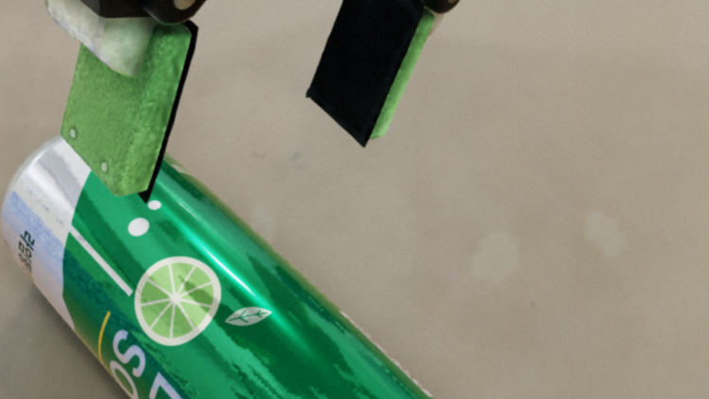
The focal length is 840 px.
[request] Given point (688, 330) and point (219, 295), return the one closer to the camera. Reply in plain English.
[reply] Point (219, 295), it seems.
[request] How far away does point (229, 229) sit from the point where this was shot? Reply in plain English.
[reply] 8 in from the camera.
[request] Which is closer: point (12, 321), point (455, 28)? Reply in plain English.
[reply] Point (12, 321), I think.
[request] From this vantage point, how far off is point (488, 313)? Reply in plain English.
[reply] Approximately 11 in.
